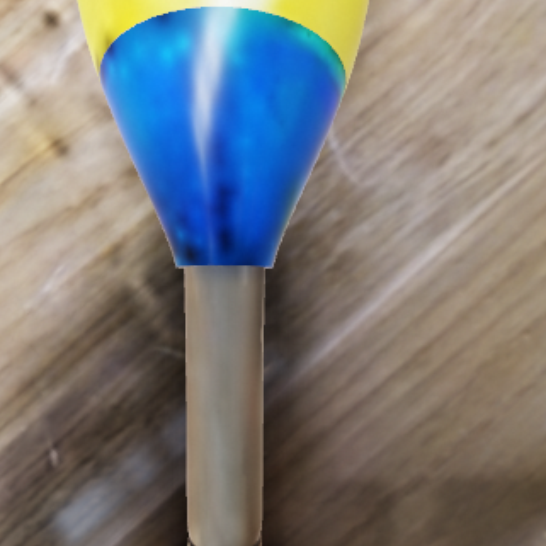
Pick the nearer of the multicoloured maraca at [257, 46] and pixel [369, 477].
The multicoloured maraca at [257, 46].
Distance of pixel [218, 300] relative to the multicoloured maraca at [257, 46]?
About 4 cm.
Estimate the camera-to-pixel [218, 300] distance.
About 6 cm.
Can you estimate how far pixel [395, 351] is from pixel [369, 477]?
About 3 cm.
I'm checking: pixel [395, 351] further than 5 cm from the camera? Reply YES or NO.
YES.
